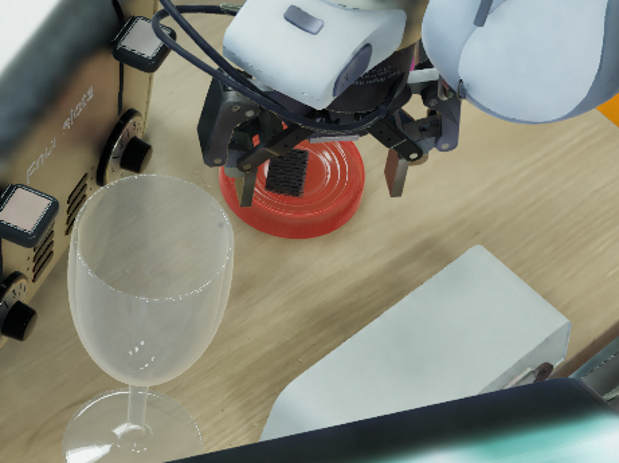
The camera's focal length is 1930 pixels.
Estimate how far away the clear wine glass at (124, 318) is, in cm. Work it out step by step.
Real span ≈ 7.4 cm
Edge pixels: (72, 317), (221, 322)
Span in pixels = √((221 − 72)² + (322 − 317)²) = 149 px
Depth = focal length × real span / span in pixels = 1930 × 7.4 / 149 = 95.9 cm
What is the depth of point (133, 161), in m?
1.163
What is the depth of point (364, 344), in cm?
110.7
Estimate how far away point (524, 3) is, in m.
0.869
